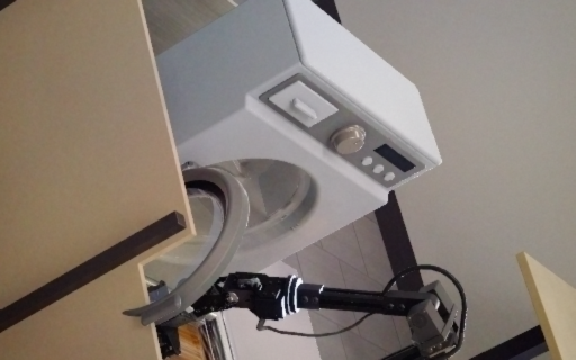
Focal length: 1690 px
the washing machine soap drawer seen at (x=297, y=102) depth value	220 cm.
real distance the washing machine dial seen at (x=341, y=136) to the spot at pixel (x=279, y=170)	22 cm.
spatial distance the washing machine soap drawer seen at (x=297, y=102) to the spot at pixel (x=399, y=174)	29 cm.
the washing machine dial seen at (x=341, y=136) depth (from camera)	230 cm.
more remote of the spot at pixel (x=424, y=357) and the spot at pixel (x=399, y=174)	The spot at pixel (x=399, y=174).
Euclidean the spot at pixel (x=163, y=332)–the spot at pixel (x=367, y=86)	44 cm.
